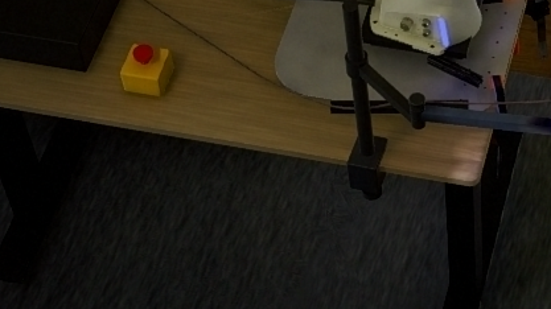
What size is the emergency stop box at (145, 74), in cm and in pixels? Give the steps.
Actual size ≈ 9.6 cm
Edges: (141, 93), (152, 46)
Apparent size = √((152 − 141)² + (93 − 46)²) = 48 px
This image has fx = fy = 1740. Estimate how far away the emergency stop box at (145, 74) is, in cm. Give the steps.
Depth = focal length × actual size / apparent size = 1740 × 9.6 / 48 = 348.0 cm
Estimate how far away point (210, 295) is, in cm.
407.1
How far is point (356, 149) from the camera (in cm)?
335.3
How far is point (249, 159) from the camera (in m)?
4.33
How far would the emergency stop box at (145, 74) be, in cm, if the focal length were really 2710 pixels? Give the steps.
Depth = focal length × actual size / apparent size = 2710 × 9.6 / 48 = 542.0 cm
